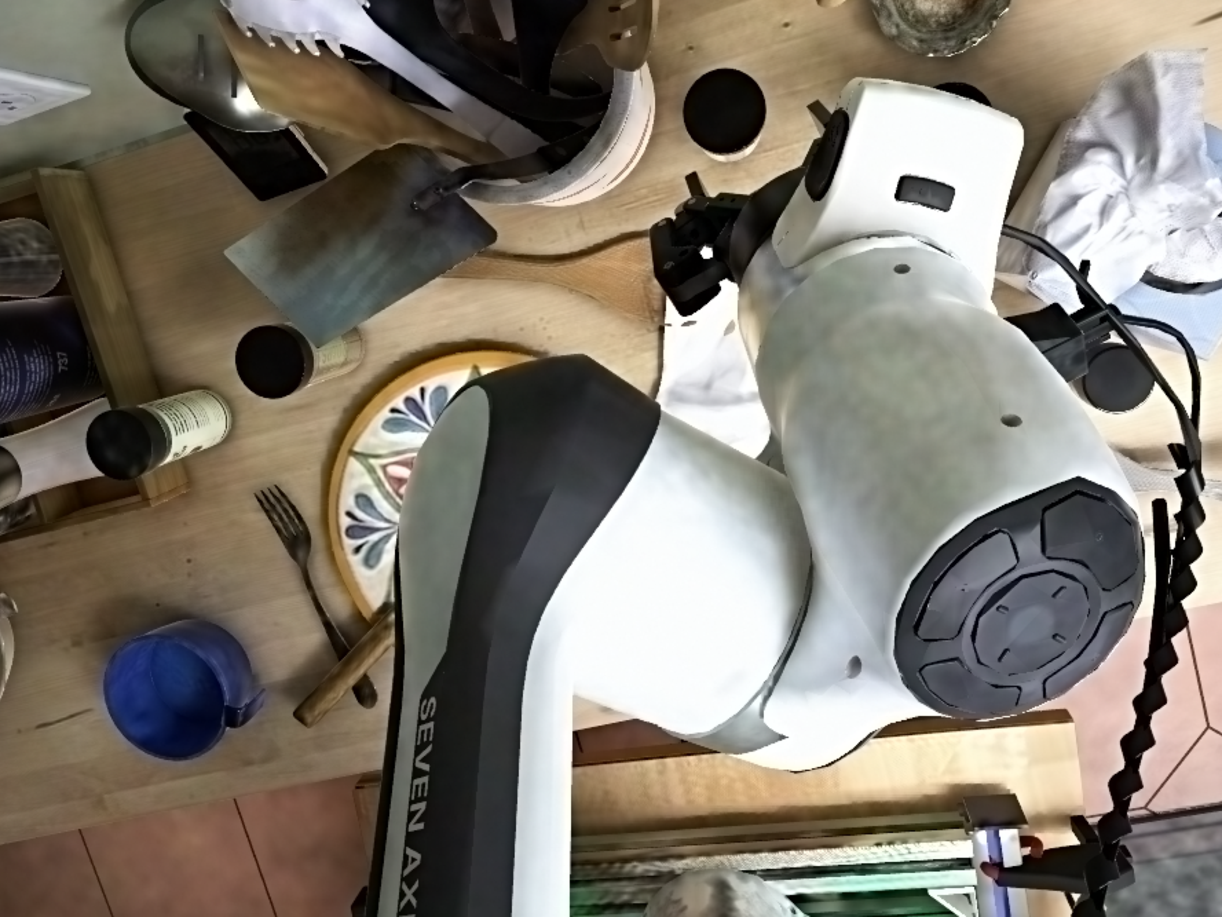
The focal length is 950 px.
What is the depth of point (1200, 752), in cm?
163.7
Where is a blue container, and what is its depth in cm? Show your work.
Pixel: (200, 689)
Edge pixels: (149, 632), (211, 747)
Apparent size = √((211 - 149)² + (747 - 632)²) = 131 px
True size ≈ 10.6 cm
Depth = focal length · true size / apparent size = 950 · 10.6 / 131 = 76.9 cm
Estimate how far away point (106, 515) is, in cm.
73.1
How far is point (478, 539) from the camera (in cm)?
25.2
